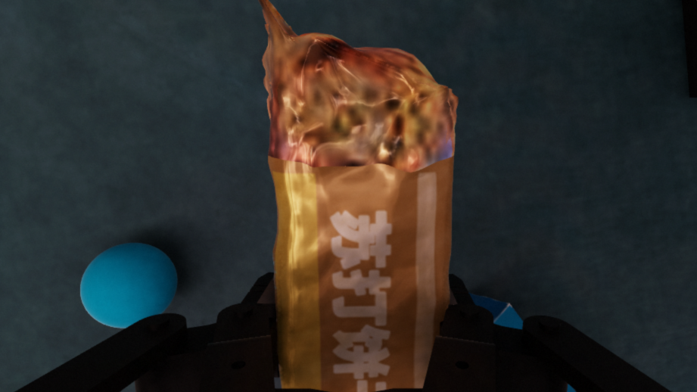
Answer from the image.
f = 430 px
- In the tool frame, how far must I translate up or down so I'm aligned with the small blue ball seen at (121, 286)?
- down 35 millimetres
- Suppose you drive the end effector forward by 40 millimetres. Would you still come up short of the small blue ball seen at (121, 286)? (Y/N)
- Y
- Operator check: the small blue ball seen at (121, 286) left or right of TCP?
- left
